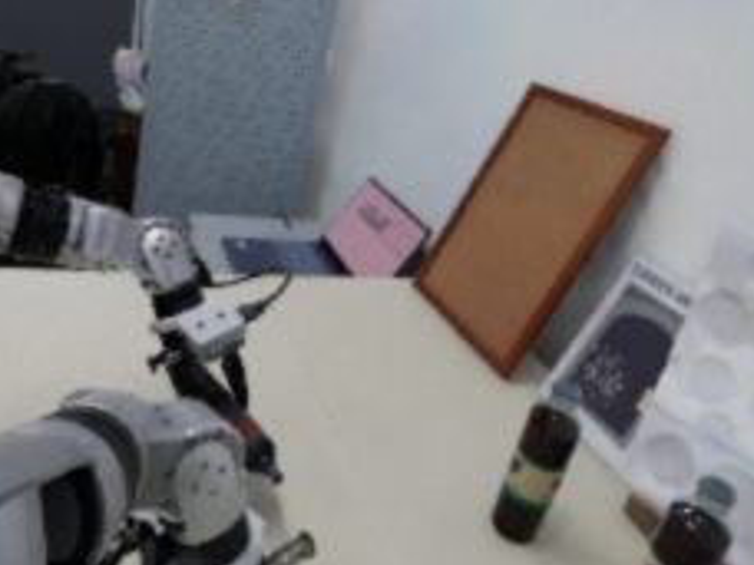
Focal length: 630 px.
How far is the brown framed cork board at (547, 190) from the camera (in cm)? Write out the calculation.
Real size ~ 41.9 cm
Edge pixels: (456, 329), (603, 105)
Size in the image = sqrt((603 - 456)**2 + (329 - 105)**2) = 268 px
Distance from the camera = focal length * real size / size in the image = 630 * 41.9 / 268 = 98.5 cm
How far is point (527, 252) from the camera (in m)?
0.981
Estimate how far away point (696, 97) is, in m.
0.834
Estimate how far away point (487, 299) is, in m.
1.013
